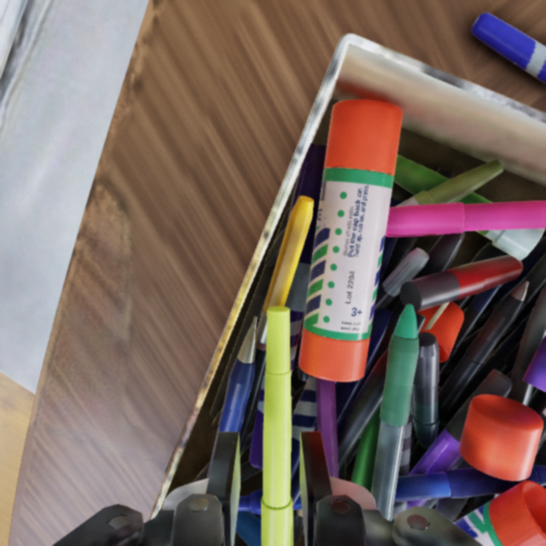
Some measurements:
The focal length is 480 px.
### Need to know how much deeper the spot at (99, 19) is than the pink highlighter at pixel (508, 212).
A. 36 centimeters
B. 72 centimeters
A.

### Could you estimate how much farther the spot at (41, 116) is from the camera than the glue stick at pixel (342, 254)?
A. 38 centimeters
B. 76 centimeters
A.

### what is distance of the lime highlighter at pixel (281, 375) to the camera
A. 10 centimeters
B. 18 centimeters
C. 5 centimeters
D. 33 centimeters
B.

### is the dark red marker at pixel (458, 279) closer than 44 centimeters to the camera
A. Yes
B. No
A.

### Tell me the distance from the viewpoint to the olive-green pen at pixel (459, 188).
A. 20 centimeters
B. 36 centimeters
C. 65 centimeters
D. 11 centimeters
A.

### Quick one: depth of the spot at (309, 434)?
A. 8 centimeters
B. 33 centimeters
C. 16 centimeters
C.

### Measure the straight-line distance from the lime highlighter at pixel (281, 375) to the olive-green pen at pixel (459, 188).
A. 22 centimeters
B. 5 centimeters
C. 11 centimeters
C.

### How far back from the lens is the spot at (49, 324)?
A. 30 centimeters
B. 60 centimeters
B.

